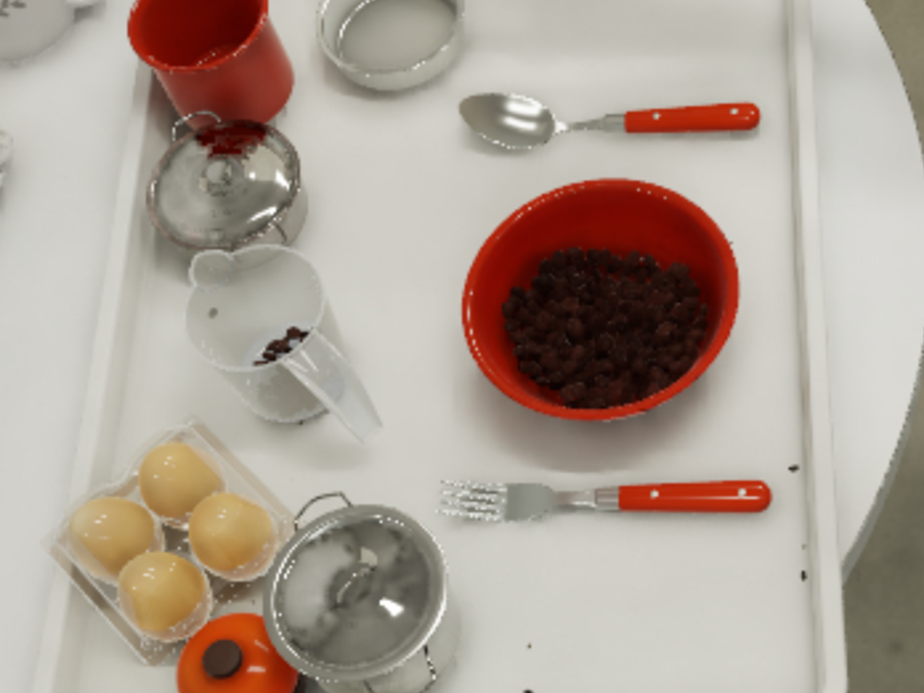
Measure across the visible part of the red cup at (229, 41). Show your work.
Actual size ≈ 7.9 cm
Edges: (154, 68), (273, 26)
Size in pixels = √((273 - 154)² + (68 - 26)²) = 126 px
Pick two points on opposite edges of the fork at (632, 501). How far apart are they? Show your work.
Actual size ≈ 19.0 cm
Edges: (441, 501), (770, 501)
Size in pixels = 770 - 441 = 329 px
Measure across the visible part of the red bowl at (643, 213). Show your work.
Actual size ≈ 16.1 cm
Edges: (462, 298), (738, 298)
Size in pixels = 738 - 462 = 276 px
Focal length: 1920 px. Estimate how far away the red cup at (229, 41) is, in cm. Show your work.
Depth = focal length × actual size / size in pixels = 1920 × 7.9 / 126 = 120.4 cm
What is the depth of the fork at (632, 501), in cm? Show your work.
Depth = focal length × actual size / size in pixels = 1920 × 19.0 / 329 = 110.9 cm
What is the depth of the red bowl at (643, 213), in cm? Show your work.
Depth = focal length × actual size / size in pixels = 1920 × 16.1 / 276 = 112.0 cm
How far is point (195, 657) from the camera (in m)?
1.04
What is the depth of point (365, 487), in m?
1.13
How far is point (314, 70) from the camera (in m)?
1.29
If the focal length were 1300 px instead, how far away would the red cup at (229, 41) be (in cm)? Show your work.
Depth = focal length × actual size / size in pixels = 1300 × 7.9 / 126 = 81.5 cm
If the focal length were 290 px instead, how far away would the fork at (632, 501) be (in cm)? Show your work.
Depth = focal length × actual size / size in pixels = 290 × 19.0 / 329 = 16.7 cm
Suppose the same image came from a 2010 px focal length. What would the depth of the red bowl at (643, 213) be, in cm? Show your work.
Depth = focal length × actual size / size in pixels = 2010 × 16.1 / 276 = 117.3 cm
